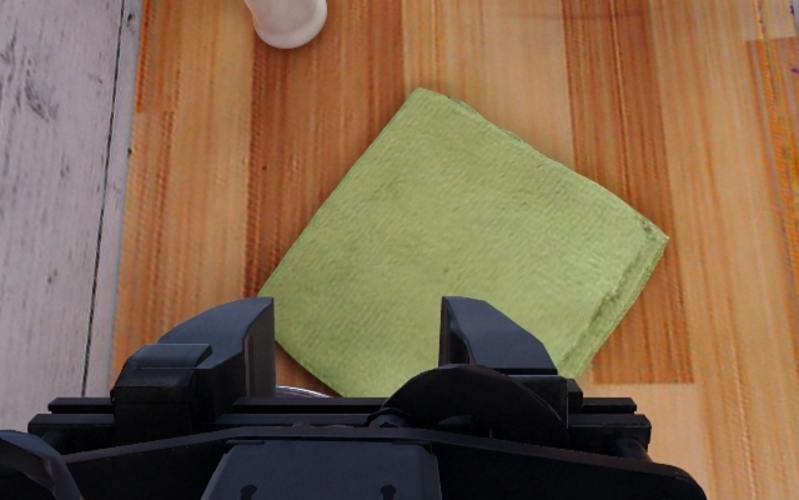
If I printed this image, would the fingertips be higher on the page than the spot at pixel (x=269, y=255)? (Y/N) N
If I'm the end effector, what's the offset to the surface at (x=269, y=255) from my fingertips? 3.9 centimeters left, then 0.1 centimeters up, then 9.2 centimeters forward
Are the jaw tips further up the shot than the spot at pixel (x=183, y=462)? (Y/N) Y
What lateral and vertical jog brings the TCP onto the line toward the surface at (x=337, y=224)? 1.3 centimeters left, then 1.4 centimeters up
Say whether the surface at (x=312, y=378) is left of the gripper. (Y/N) Y
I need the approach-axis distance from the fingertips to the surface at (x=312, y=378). 7.1 centimeters
